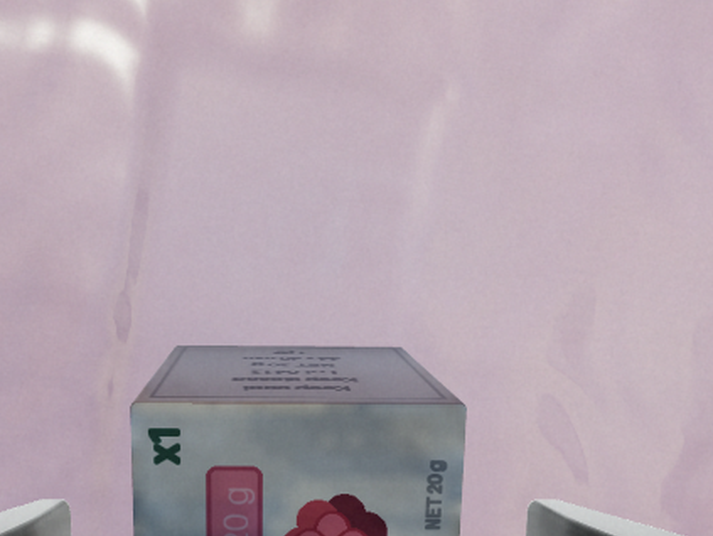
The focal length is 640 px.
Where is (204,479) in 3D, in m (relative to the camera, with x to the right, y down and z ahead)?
(-0.021, 0.028, 0.082)

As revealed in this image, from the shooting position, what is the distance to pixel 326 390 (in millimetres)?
91

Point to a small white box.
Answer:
[282, 455]

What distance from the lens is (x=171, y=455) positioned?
0.268 feet

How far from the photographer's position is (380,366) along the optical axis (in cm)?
10.8

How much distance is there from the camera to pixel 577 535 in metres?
0.084

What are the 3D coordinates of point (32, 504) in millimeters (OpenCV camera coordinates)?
(-47, 34, 85)

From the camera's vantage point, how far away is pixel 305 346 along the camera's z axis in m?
0.124

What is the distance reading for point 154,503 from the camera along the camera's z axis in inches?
3.22

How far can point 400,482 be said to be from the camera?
0.283 ft

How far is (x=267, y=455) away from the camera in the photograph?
0.083 m
